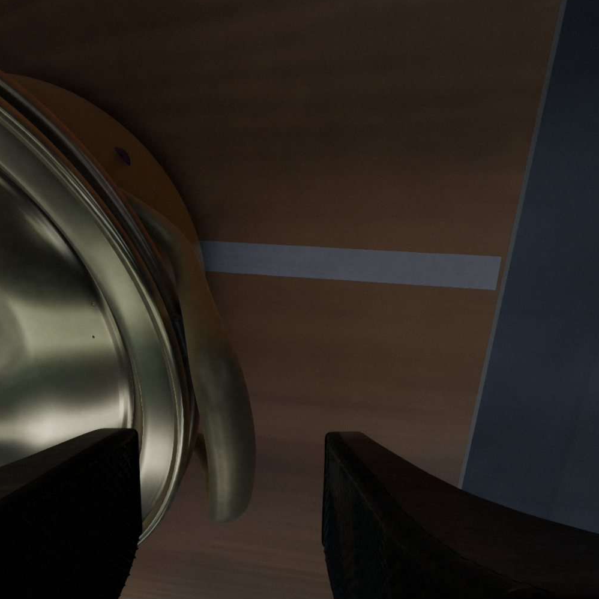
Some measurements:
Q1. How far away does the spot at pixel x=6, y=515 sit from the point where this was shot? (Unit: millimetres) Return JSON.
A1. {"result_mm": 48}

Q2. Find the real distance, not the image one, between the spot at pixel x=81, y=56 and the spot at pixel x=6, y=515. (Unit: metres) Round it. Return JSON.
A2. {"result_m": 0.16}

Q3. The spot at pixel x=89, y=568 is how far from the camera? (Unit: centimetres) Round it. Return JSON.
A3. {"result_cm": 7}

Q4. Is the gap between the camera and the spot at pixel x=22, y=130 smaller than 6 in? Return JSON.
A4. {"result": true}

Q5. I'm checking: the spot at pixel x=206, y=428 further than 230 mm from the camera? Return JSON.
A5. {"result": false}

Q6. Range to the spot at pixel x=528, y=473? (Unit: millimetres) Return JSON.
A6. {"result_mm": 1109}

